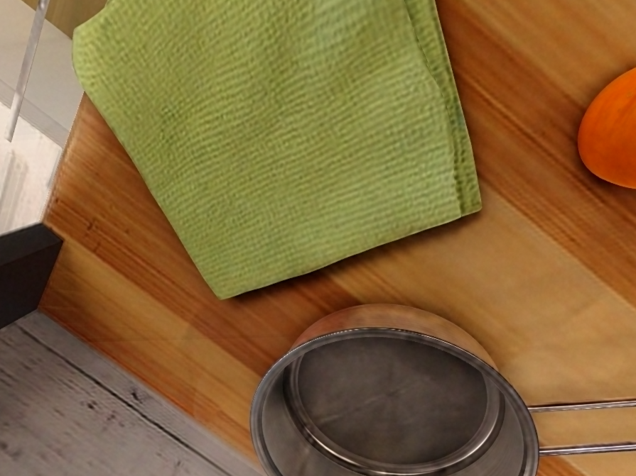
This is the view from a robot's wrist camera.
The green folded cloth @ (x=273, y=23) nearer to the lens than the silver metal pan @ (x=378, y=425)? yes
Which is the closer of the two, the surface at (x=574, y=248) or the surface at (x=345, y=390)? the surface at (x=574, y=248)
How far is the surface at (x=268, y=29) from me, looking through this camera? 0.107 m
